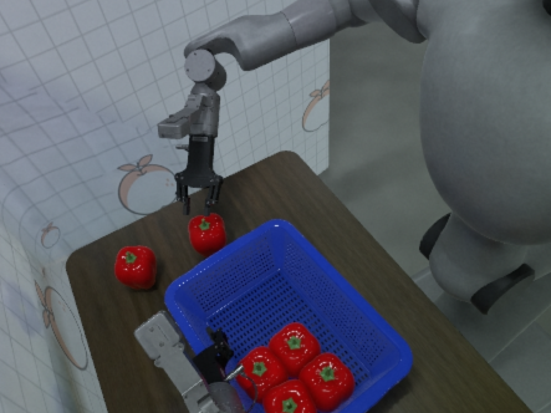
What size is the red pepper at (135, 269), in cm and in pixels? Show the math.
Physical size: about 8.4 cm
Edge pixels: (135, 246), (135, 288)
Size in the image = 288 - 246 = 42 px
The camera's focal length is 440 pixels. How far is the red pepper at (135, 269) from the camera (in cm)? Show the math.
Distance from the camera = focal length * physical size / size in the image = 440 * 8.4 / 42 = 88.0 cm
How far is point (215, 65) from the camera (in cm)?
79.4
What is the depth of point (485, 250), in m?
0.632
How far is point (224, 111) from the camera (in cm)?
131.4
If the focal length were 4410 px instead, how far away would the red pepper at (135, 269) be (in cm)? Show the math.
Distance from the camera = focal length * physical size / size in the image = 4410 * 8.4 / 42 = 882.0 cm
